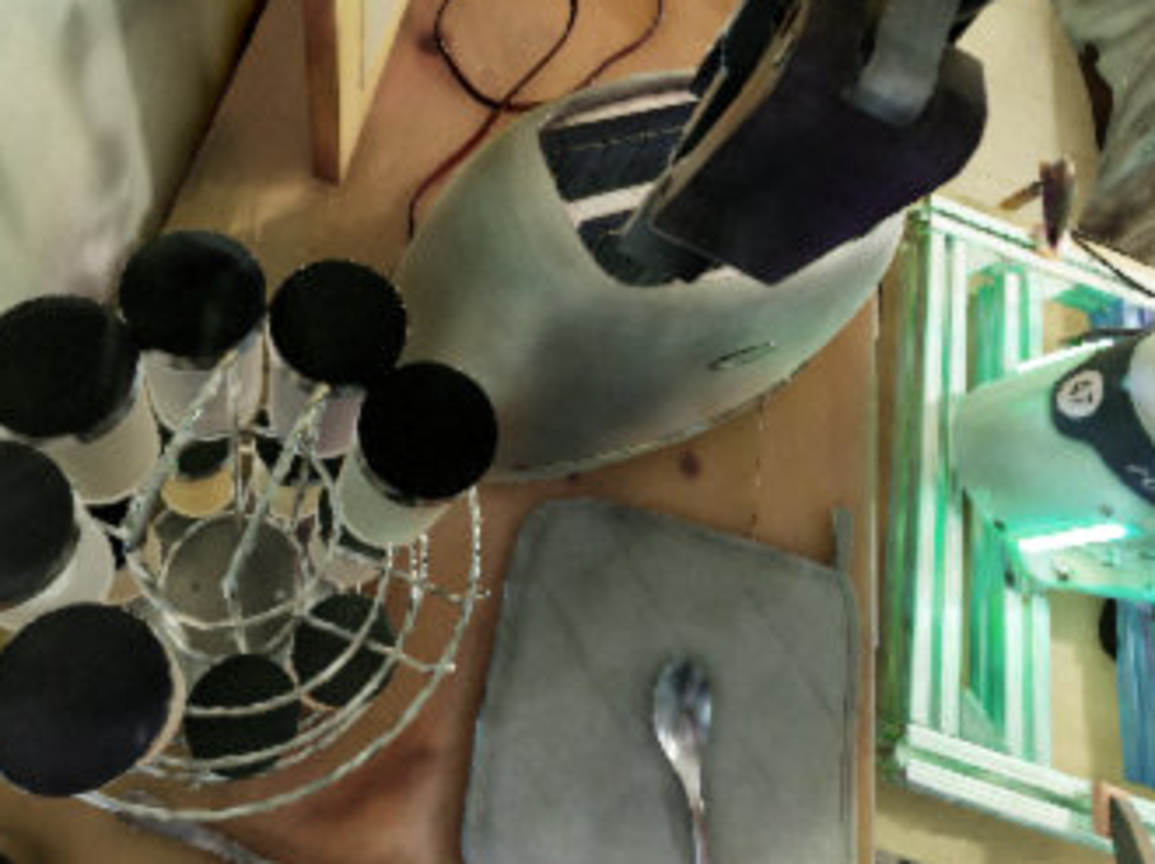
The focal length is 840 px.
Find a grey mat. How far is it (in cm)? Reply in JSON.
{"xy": [575, 851], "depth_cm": 42.0}
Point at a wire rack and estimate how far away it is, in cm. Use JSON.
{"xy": [208, 578], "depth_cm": 44.6}
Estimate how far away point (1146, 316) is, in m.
0.786
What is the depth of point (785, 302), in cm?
38.2
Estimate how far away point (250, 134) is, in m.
0.577
